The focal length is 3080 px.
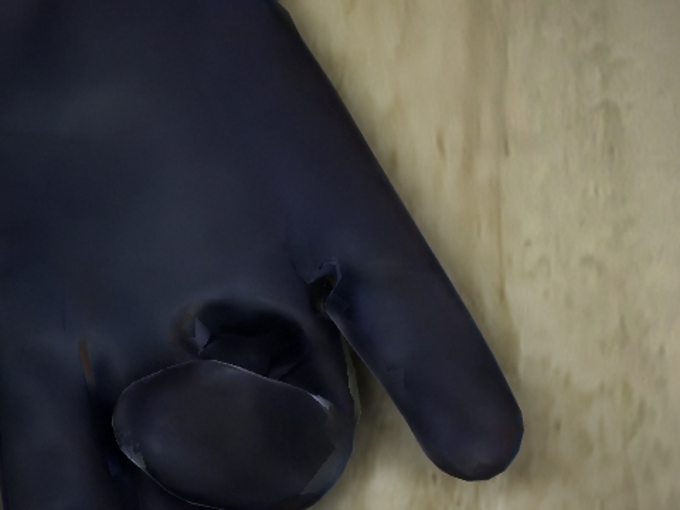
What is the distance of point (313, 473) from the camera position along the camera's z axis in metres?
0.497

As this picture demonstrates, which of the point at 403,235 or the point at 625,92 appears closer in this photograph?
the point at 403,235

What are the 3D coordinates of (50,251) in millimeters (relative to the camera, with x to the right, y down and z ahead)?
(-47, -1, 504)

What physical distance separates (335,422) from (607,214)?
66mm

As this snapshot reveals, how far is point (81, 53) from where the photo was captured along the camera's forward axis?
0.520 metres

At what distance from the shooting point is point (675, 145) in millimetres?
540

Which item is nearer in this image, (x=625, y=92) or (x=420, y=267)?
(x=420, y=267)

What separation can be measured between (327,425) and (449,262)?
0.044 metres

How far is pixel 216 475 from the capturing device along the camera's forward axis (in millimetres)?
485

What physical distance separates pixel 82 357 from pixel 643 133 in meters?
0.111

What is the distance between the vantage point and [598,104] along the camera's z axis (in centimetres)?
54.2

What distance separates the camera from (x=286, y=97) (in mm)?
520

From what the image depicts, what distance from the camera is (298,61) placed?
20.66 inches

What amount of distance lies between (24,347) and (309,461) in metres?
0.049

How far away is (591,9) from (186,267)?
0.093m

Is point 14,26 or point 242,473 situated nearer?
point 242,473

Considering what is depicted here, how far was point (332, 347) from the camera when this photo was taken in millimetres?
509

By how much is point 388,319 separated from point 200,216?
0.126ft

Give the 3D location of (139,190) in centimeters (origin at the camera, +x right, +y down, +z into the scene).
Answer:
(-3.3, -1.1, 51.3)

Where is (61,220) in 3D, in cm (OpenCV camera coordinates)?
(-4.6, -0.6, 50.9)

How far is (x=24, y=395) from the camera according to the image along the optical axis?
49.6 cm
